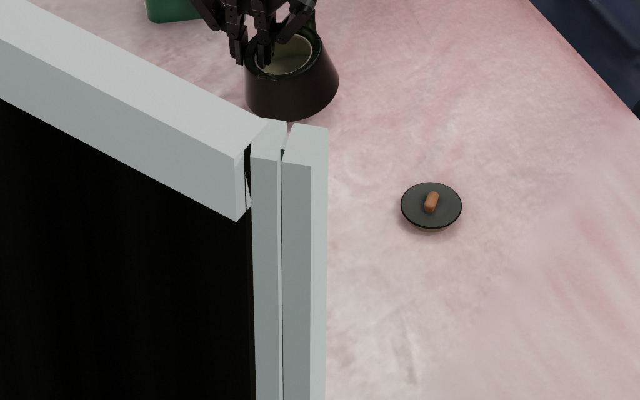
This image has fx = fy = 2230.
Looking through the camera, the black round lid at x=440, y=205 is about 2.13 metres away.
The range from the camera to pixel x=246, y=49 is 2.20 metres.
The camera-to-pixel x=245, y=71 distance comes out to 2.19 metres.
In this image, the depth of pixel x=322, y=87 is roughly 2.19 metres.
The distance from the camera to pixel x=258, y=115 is 2.21 metres.
